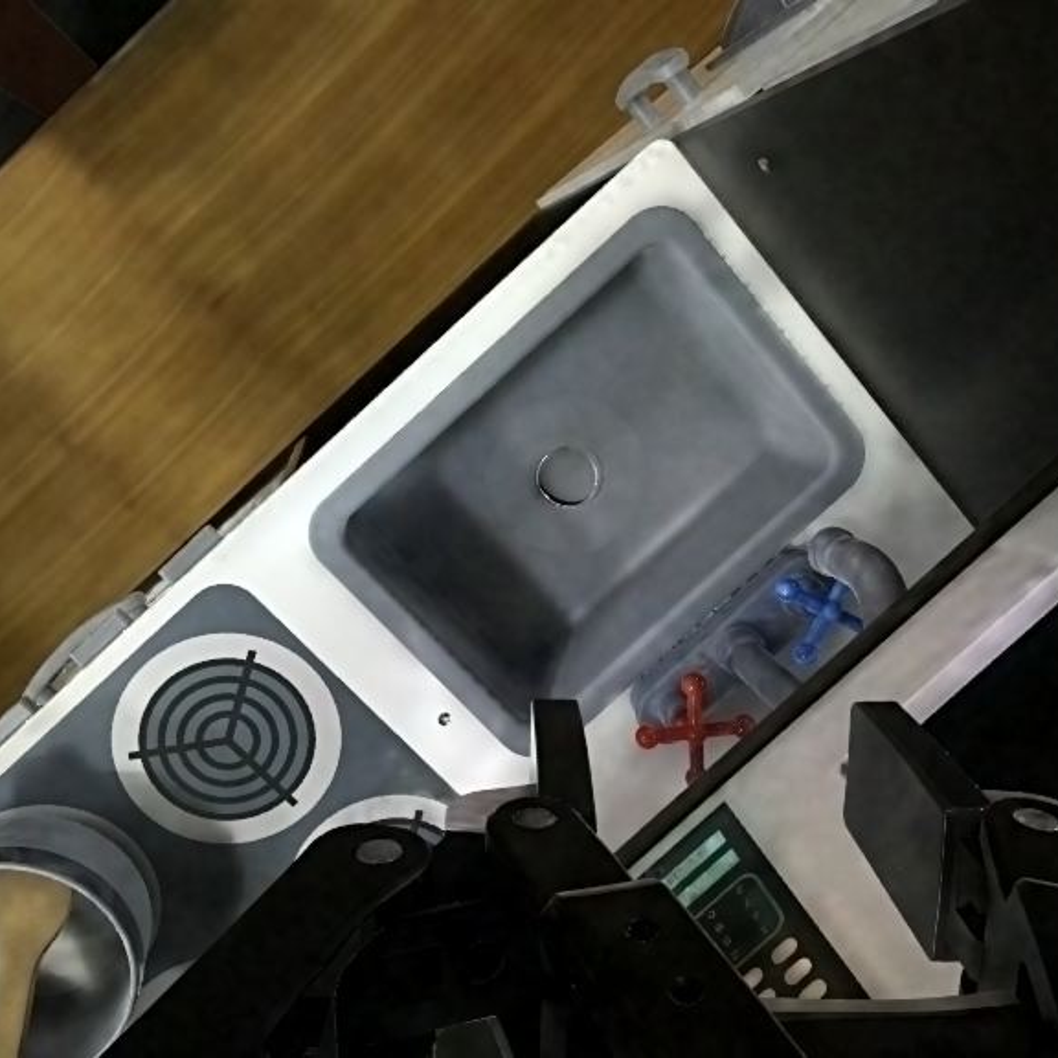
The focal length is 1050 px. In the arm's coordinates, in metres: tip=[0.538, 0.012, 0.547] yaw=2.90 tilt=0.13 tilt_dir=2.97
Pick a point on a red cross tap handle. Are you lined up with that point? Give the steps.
Red cross tap handle: pixel (693, 686)
Going straight down, the gripper lands at: (450, 434)
Offset right in the picture ≈ 0.106 m
Offset up in the picture ≈ -0.109 m
Picture right, in the arm's axes = (cos(yaw), sin(yaw)) = (cos(2.90), sin(2.90)) = (-0.971, 0.239)
Picture up, in the arm's axes = (-sin(yaw), cos(yaw)) = (-0.239, -0.971)
Move = offset right × picture right + offset up × picture up = 0.106 × (-0.971, 0.239) + (-0.109) × (-0.239, -0.971) = (-0.077, 0.131) m
Goal = tip + move = (0.538, 0.012) + (-0.077, 0.131) = (0.461, 0.143) m
Distance to move = √((-0.077)² + 0.131²) = 0.152 m
Lined up (within 0.02 m)? 0.152 ≥ 0.02, so no
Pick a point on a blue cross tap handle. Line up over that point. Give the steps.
Blue cross tap handle: pixel (809, 601)
Going straight down, the gripper lands at: (450, 434)
Offset right in the picture ≈ 0.164 m
Offset up in the picture ≈ -0.068 m
Picture right, in the arm's axes = (cos(yaw), sin(yaw)) = (cos(2.90), sin(2.90)) = (-0.971, 0.239)
Picture up, in the arm's axes = (-sin(yaw), cos(yaw)) = (-0.239, -0.971)
Move = offset right × picture right + offset up × picture up = 0.164 × (-0.971, 0.239) + (-0.068) × (-0.239, -0.971) = (-0.143, 0.105) m
Goal = tip + move = (0.538, 0.012) + (-0.143, 0.105) = (0.395, 0.117) m
Distance to move = √((-0.143)² + 0.105²) = 0.177 m
Lined up to begin with (within 0.02 m)? 0.177 ≥ 0.02, so no
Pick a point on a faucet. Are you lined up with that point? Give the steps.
Faucet: pixel (873, 566)
Going straight down, the gripper lands at: (450, 434)
Offset right in the picture ≈ 0.149 m
Offset up in the picture ≈ -0.029 m
Picture right, in the arm's axes = (cos(yaw), sin(yaw)) = (cos(2.90), sin(2.90)) = (-0.971, 0.239)
Picture up, in the arm's axes = (-sin(yaw), cos(yaw)) = (-0.239, -0.971)
Move = offset right × picture right + offset up × picture up = 0.149 × (-0.971, 0.239) + (-0.029) × (-0.239, -0.971) = (-0.138, 0.064) m
Goal = tip + move = (0.538, 0.012) + (-0.138, 0.064) = (0.400, 0.076) m
Distance to move = √((-0.138)² + 0.064²) = 0.152 m
Lined up (within 0.02 m)? 0.152 ≥ 0.02, so no
